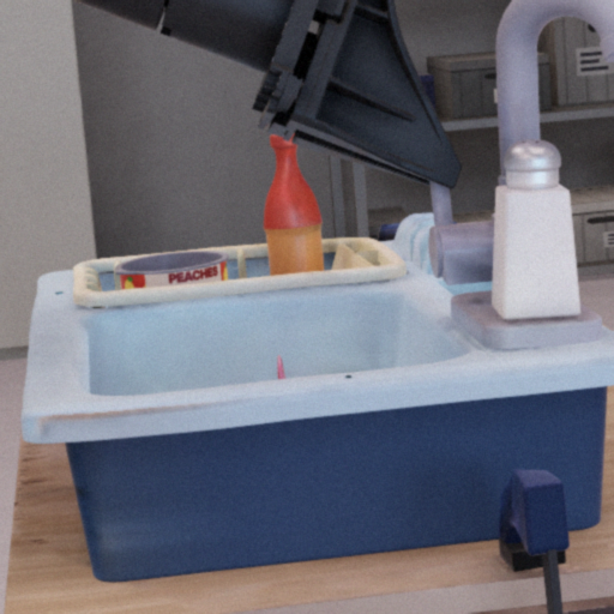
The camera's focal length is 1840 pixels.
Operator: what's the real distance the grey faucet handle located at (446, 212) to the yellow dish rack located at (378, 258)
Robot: 21.1 cm.
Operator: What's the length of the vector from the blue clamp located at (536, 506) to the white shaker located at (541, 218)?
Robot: 14.0 cm.
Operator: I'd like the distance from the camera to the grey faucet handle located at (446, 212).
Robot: 86.9 cm.
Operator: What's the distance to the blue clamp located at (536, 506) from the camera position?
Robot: 74.3 cm.
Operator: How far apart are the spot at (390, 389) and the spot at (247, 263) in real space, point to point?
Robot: 36.6 cm.
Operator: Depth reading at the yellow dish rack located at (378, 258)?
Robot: 107.9 cm.
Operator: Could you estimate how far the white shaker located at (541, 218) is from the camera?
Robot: 81.6 cm.
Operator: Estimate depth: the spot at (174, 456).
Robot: 78.7 cm.
